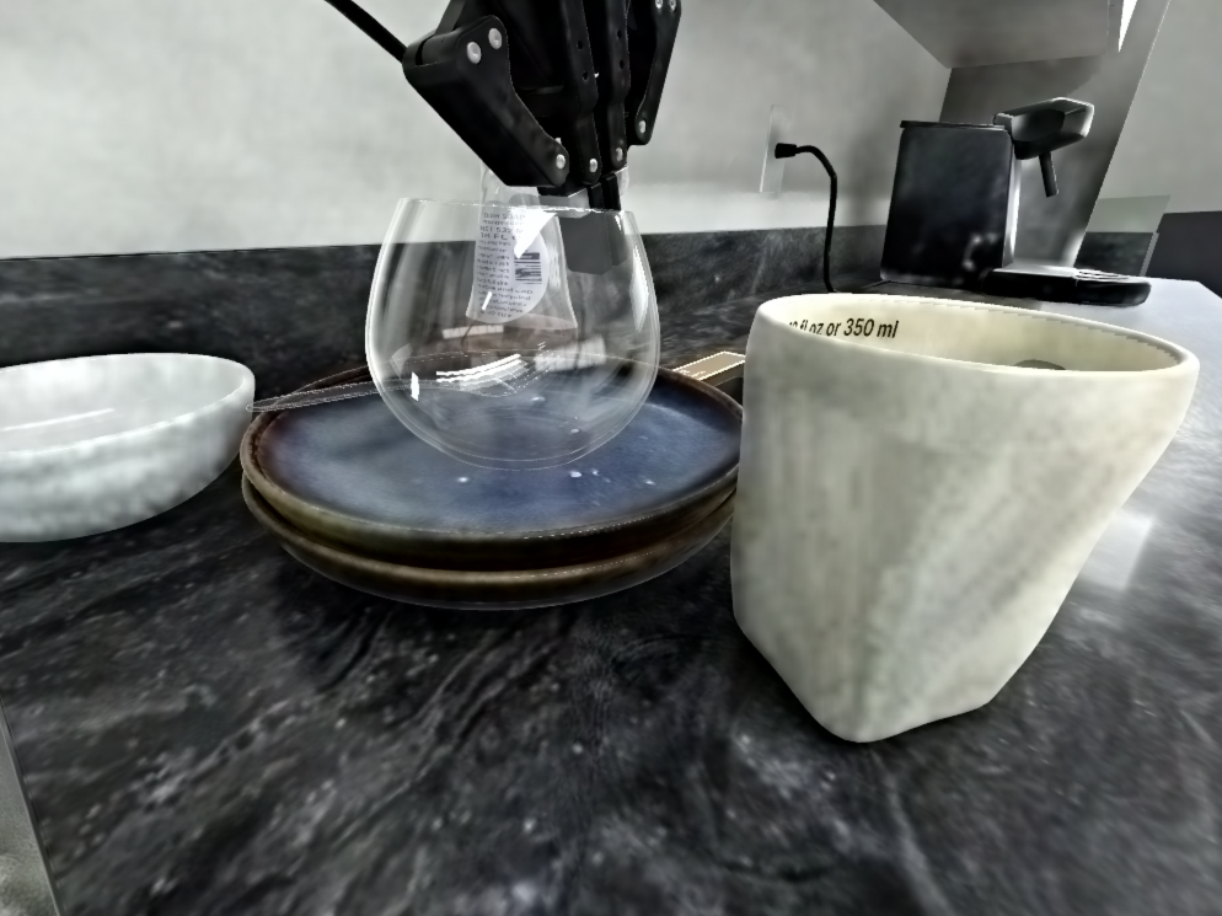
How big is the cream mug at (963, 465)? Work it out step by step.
True size ≈ 12.3 cm
Opposite edges: (942, 719), (977, 302)
Apparent size = √((977 - 942)² + (719 - 302)²) = 418 px
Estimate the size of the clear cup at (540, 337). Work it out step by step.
True size ≈ 10.6 cm
Opposite edges: (365, 327), (660, 345)
Apparent size = √((660 - 365)² + (345 - 327)²) = 296 px
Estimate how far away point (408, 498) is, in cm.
21.7
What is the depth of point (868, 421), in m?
0.117
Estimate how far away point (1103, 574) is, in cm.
23.7
